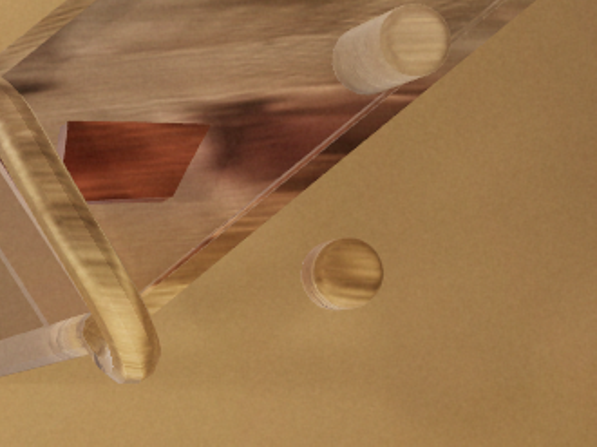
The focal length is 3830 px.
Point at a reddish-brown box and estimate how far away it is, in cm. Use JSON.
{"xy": [132, 145], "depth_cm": 298.4}
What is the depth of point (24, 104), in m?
2.899
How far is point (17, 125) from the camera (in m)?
2.884
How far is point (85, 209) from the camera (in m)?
2.879
